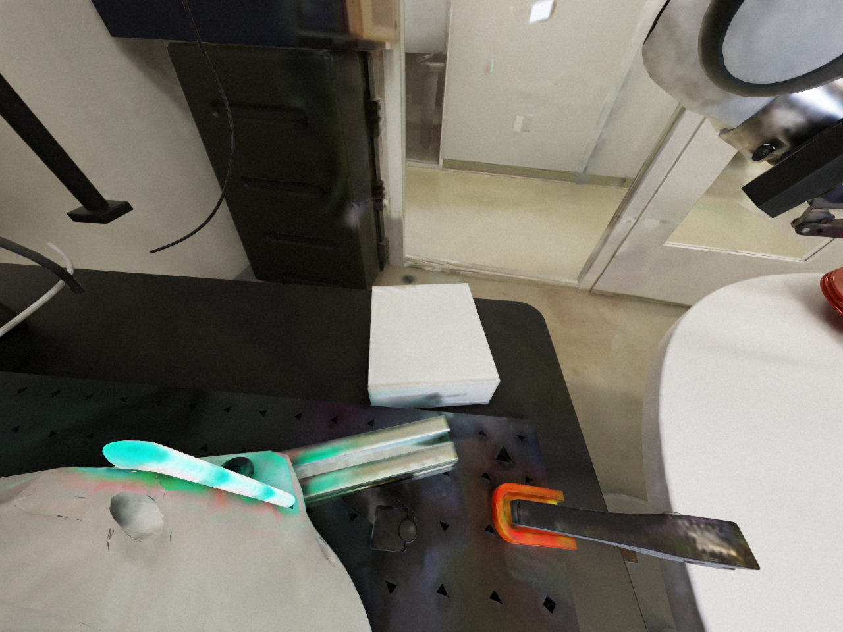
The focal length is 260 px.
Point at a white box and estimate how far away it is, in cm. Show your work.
Position in the image: (456, 398)
Endpoints: (370, 402), (492, 394)
Size in pixels = √((492 − 370)² + (402 − 394)²) = 122 px
True size ≈ 8.9 cm
Distance = focal length × true size ÷ size in pixels = 260 × 8.9 ÷ 122 = 19.0 cm
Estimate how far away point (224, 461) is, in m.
0.122
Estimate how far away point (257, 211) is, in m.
1.047
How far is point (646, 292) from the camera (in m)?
1.407
